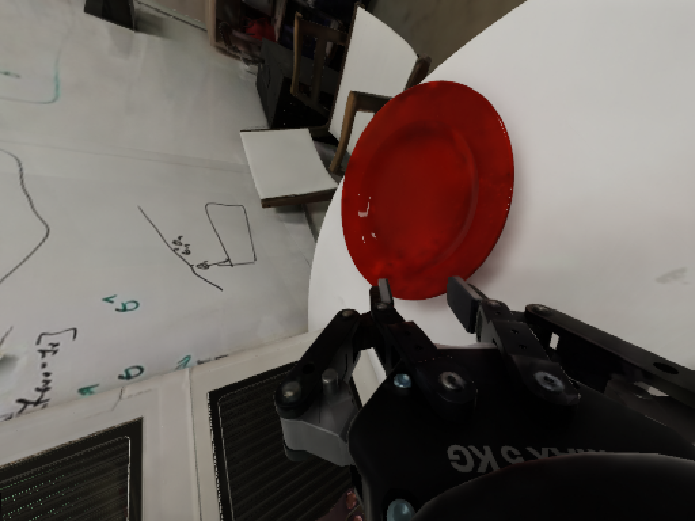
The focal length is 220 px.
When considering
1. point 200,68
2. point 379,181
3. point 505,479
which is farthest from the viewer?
point 200,68

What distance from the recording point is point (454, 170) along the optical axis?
0.26m

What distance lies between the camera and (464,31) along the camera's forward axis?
36.34 inches

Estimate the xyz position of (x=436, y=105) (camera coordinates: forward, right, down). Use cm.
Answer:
(24.6, 9.8, -17.1)

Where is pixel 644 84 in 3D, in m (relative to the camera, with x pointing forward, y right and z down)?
(0.150, 0.199, -0.118)

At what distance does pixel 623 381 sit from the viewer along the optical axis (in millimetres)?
75

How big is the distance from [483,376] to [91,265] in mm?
825

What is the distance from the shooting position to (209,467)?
0.25 m

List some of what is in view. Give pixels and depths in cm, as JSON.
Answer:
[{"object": "red dish", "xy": [447, 187], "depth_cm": 26.5}]

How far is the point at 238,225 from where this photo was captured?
794 mm

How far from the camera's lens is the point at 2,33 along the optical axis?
75.2 cm

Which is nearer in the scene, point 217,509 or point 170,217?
point 217,509

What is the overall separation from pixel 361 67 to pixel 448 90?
0.86m

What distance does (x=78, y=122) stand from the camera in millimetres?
716

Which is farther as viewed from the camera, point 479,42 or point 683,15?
point 479,42

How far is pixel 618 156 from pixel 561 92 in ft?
0.23

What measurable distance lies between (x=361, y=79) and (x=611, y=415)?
111.8 cm

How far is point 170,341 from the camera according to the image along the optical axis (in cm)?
54.5
